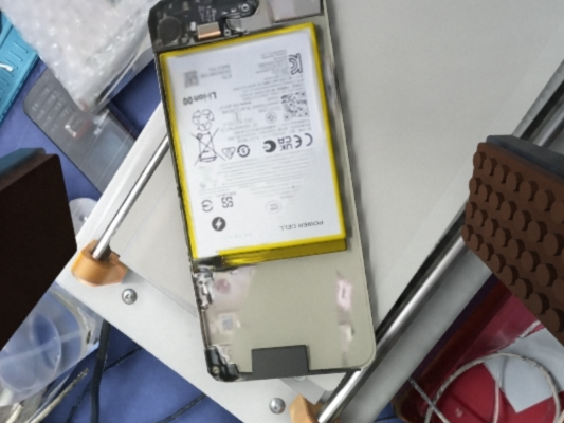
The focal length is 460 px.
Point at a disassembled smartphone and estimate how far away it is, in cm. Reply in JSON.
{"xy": [306, 270], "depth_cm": 19.5}
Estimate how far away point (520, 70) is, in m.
0.180
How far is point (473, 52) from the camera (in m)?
0.182
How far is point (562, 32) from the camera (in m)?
0.177
